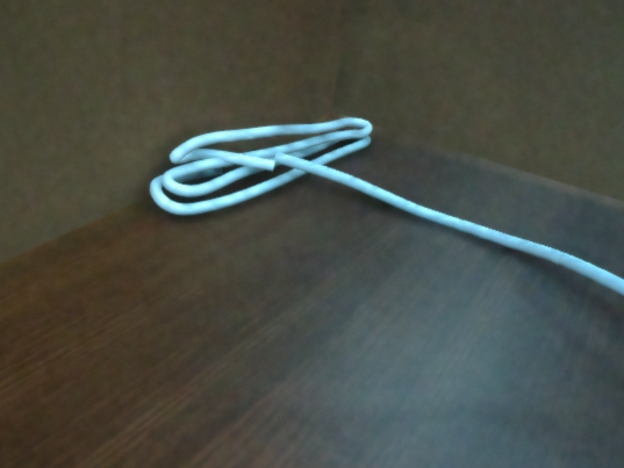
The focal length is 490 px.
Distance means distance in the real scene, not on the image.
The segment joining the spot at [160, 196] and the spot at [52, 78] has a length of eighty-seven millimetres.
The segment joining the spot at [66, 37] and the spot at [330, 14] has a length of two hundred sixty-seven millimetres.
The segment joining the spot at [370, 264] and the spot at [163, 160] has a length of one hundred forty-eight millimetres.
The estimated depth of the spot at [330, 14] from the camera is four hundred thirty-seven millimetres.
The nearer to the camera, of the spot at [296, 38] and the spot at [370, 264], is the spot at [370, 264].
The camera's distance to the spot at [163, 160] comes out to three hundred fourteen millimetres.
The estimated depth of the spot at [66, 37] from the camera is two hundred twenty-seven millimetres.
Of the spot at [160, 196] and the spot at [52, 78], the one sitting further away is the spot at [160, 196].
